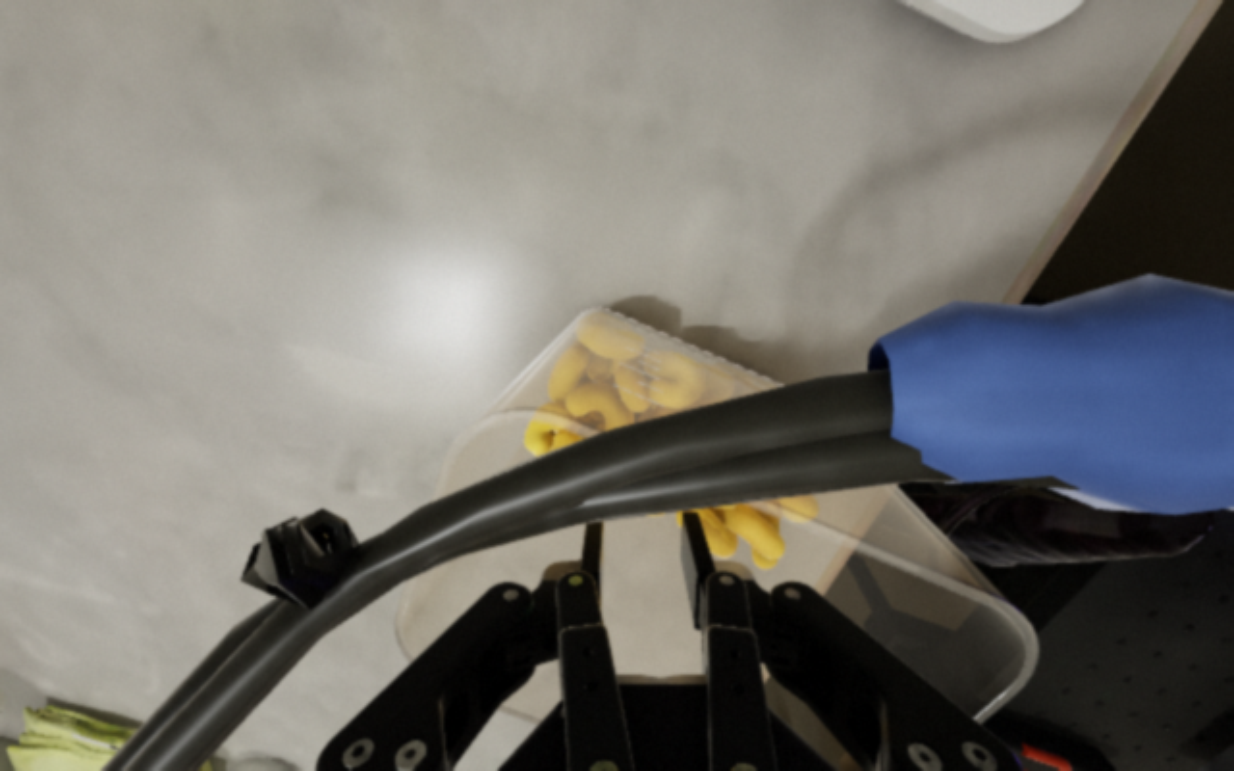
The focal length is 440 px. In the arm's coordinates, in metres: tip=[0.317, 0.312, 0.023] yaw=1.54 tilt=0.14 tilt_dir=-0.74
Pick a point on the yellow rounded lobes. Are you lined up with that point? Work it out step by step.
Yellow rounded lobes: pixel (747, 519)
Going straight down, the gripper lands at: (645, 476)
Gap right in the picture ~ 0.051 m
Gap up in the picture ~ -0.017 m
Picture right, in the arm's axes = (cos(yaw), sin(yaw)) = (cos(1.54), sin(1.54)) = (0.031, 1.000)
Picture up, in the arm's axes = (-sin(yaw), cos(yaw)) = (-1.000, 0.031)
Move = gap right * picture right + gap up * picture up = 0.051 * (0.031, 1.000) + (-0.017) * (-1.000, 0.031) = (0.019, 0.050) m
New position = tip + move = (0.317, 0.312) + (0.019, 0.050) = (0.336, 0.362) m
Length of the move = sqrt(0.019**2 + 0.050**2) = 0.053 m
Lined up (within 0.02 m)? 0.053 >= 0.02, so no
